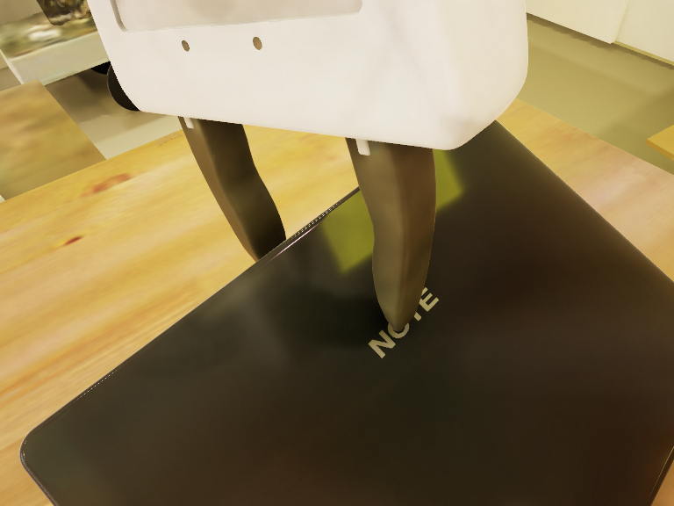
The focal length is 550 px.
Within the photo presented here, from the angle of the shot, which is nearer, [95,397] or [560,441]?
[95,397]

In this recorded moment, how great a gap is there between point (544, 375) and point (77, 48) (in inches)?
74.42

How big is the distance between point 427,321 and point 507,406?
0.167ft

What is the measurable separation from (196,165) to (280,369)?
31.0 centimetres

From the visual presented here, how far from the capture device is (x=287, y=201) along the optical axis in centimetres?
45.0

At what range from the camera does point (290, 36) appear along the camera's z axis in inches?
6.71

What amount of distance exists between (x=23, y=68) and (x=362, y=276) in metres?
1.826

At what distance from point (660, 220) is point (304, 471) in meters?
0.354

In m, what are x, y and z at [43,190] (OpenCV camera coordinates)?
(-0.252, -0.054, 0.470)

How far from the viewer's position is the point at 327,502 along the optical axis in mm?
206

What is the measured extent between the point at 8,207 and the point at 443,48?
1.441 ft

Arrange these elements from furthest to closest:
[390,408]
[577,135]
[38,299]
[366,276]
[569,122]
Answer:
[569,122] > [577,135] > [38,299] > [366,276] > [390,408]

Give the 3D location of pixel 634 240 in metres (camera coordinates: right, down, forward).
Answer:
(0.221, -0.009, 0.407)

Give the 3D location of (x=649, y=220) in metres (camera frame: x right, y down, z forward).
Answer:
(0.241, -0.025, 0.422)

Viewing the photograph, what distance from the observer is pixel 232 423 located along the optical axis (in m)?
0.209

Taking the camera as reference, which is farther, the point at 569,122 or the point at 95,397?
the point at 569,122

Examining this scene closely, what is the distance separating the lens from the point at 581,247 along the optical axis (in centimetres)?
30.1

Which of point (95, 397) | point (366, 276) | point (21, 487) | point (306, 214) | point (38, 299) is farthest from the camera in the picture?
point (306, 214)

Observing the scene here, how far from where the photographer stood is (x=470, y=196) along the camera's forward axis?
0.971 ft

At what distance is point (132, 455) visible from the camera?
7.68 inches

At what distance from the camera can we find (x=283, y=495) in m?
0.203

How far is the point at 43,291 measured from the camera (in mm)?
389

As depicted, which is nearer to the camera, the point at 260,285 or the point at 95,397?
the point at 95,397
